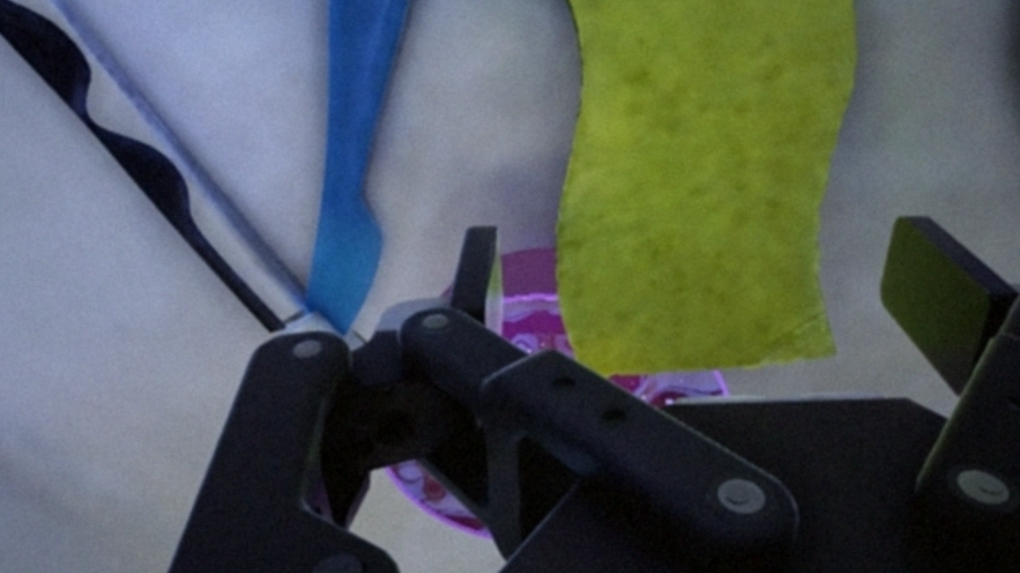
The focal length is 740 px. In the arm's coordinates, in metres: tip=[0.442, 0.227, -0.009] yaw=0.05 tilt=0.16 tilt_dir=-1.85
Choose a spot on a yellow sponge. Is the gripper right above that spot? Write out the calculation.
Yellow sponge: at (718, 172)
Going straight down, the gripper lands at: (674, 190)
Error right in the image ≈ 0.011 m
Error up in the image ≈ 0.004 m
Image right, in the arm's axes = (cos(yaw), sin(yaw)) = (cos(0.05), sin(0.05)) = (0.999, 0.050)
Image up, in the arm's axes = (-sin(yaw), cos(yaw)) = (-0.050, 0.999)
Move = error right × image right + error up × image up = 0.011 × (0.999, 0.050) + 0.004 × (-0.050, 0.999) = (0.011, 0.005) m
Target = tip + move = (0.442, 0.227) + (0.011, 0.005) = (0.453, 0.232) m
Distance to move = √(0.011² + 0.005²) = 0.012 m
Lined up (within 0.02 m)? 0.012 < 0.02, so yes
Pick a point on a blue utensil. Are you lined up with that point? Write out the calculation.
Blue utensil: at (366, 4)
Going straight down, the gripper lands at: (674, 190)
Error right in the image ≈ -0.084 m
Error up in the image ≈ 0.035 m
Image right, in the arm's axes = (cos(yaw), sin(yaw)) = (cos(0.05), sin(0.05)) = (0.999, 0.050)
Image up, in the arm's axes = (-sin(yaw), cos(yaw)) = (-0.050, 0.999)
Move = error right × image right + error up × image up = -0.084 × (0.999, 0.050) + 0.035 × (-0.050, 0.999) = (-0.086, 0.031) m
Target = tip + move = (0.442, 0.227) + (-0.086, 0.031) = (0.356, 0.258) m
Distance to move = √((-0.086)² + 0.031²) = 0.091 m
Lined up (within 0.02 m)? 0.091 ≥ 0.02, so no
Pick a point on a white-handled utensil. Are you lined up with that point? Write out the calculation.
White-handled utensil: at (12, 2)
Going straight down, the gripper lands at: (674, 190)
Error right in the image ≈ -0.182 m
Error up in the image ≈ 0.035 m
Image right, in the arm's axes = (cos(yaw), sin(yaw)) = (cos(0.05), sin(0.05)) = (0.999, 0.050)
Image up, in the arm's axes = (-sin(yaw), cos(yaw)) = (-0.050, 0.999)
Move = error right × image right + error up × image up = -0.182 × (0.999, 0.050) + 0.035 × (-0.050, 0.999) = (-0.184, 0.026) m
Target = tip + move = (0.442, 0.227) + (-0.184, 0.026) = (0.258, 0.253) m
Distance to move = √((-0.184)² + 0.026²) = 0.186 m
Lined up (within 0.02 m)? 0.186 ≥ 0.02, so no
